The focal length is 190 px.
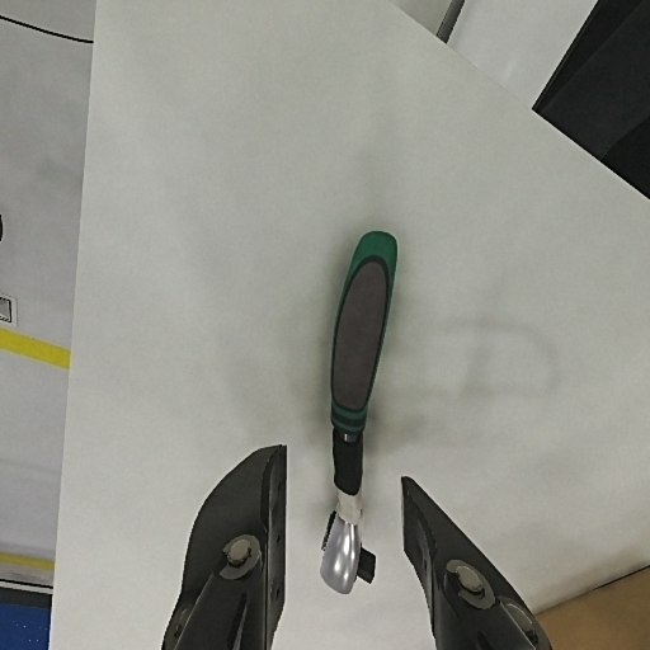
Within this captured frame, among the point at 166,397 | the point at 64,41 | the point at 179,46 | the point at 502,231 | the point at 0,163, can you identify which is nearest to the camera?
the point at 179,46

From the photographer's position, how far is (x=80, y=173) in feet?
1.899

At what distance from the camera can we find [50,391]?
2.659ft

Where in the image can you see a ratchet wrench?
(349, 397)

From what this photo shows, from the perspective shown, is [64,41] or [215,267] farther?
[64,41]

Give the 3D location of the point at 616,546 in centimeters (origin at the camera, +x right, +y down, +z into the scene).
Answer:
(25.1, 19.1, 16.3)

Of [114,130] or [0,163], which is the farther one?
[0,163]

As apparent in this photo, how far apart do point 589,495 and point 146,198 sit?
327 mm

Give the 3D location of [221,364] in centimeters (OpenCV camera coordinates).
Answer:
(-5.4, 2.1, 9.8)

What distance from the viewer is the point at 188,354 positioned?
9.6 centimetres

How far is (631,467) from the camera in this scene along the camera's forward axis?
133 millimetres

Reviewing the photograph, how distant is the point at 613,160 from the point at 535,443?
0.693 meters

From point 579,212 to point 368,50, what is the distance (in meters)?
0.106

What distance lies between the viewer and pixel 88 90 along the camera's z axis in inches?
20.56

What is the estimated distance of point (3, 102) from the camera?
0.525 meters

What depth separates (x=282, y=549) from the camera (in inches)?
2.82

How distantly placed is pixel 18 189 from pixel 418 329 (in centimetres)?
118.9

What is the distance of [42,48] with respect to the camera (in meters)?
0.495
